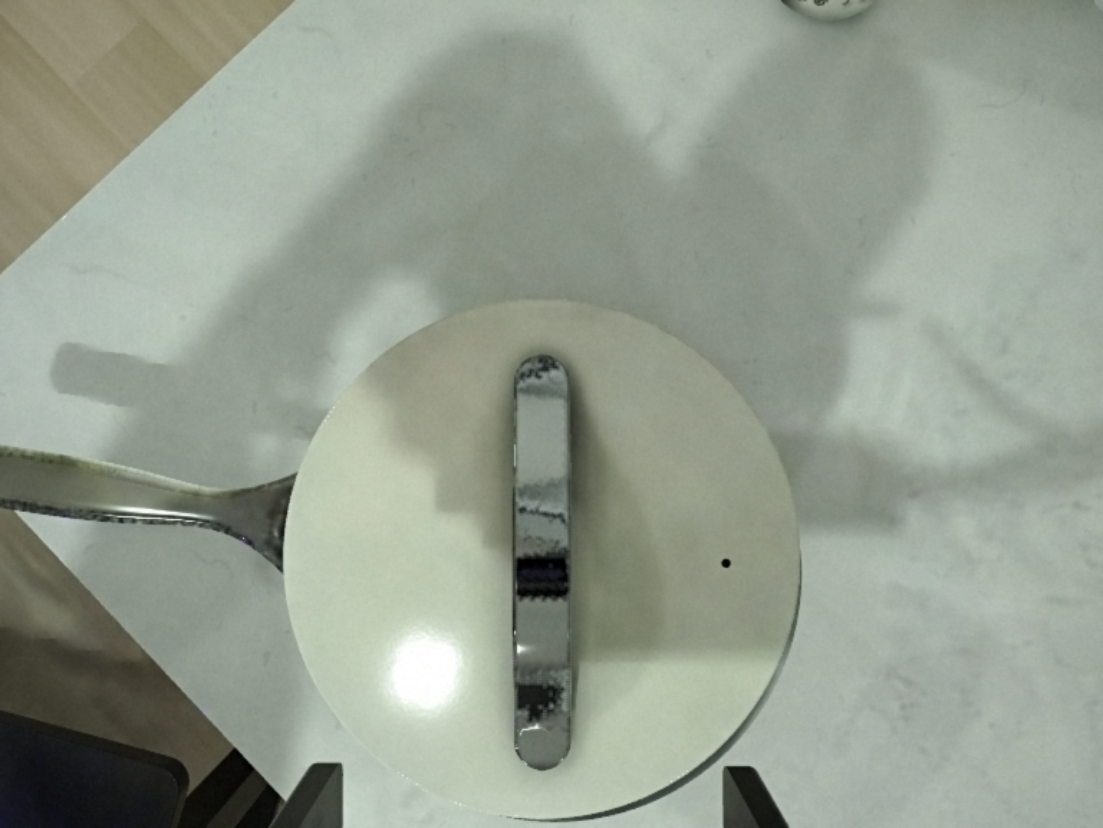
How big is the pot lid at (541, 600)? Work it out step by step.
Physical size ≈ 21.0 cm
Endpoints: (541, 299), (541, 819)
Size in pixels = 819 - 299 = 520 px
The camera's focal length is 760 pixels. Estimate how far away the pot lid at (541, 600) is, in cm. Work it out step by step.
Distance = focal length * physical size / size in pixels = 760 * 21.0 / 520 = 30.7 cm
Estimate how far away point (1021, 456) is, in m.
0.420
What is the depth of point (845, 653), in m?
0.416
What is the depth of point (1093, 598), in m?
0.418
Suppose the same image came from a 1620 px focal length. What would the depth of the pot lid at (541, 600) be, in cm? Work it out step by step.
Distance = focal length * physical size / size in pixels = 1620 * 21.0 / 520 = 65.4 cm
